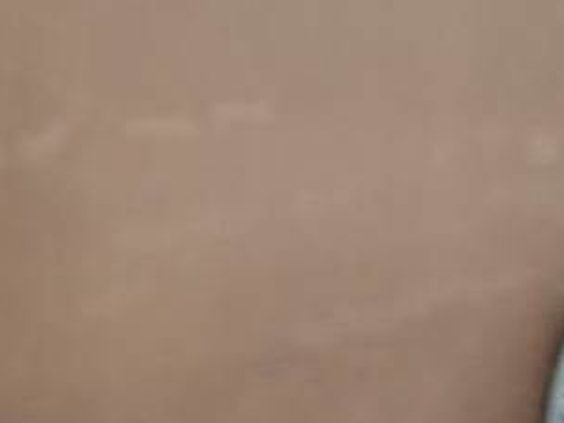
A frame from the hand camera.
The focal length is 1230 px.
Of the point at 499,223 and the point at 115,45, the more remote from the camera is the point at 499,223.
Seen from the camera, the point at 236,93 lies at a depth of 0.23 m.
Taking depth into account, the point at 396,245 and the point at 499,223 are 0.03 m apart.
